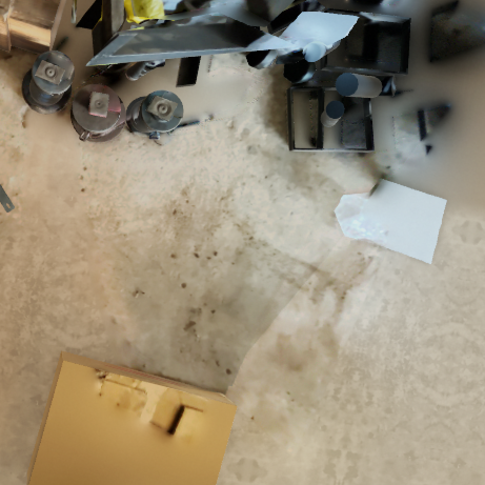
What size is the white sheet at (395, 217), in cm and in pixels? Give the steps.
True size ≈ 31.1 cm
Endpoints: (340, 199), (438, 231)
Apparent size = sqrt((438 - 340)^2 + (231 - 199)^2) = 103 px
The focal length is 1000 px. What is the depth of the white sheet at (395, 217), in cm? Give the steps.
Depth = focal length * true size / apparent size = 1000 * 31.1 / 103 = 301.9 cm
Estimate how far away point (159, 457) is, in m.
2.672
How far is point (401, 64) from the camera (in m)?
2.966
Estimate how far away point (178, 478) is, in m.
2.678
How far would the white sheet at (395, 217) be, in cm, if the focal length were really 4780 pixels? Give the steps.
Depth = focal length * true size / apparent size = 4780 * 31.1 / 103 = 1443.3 cm
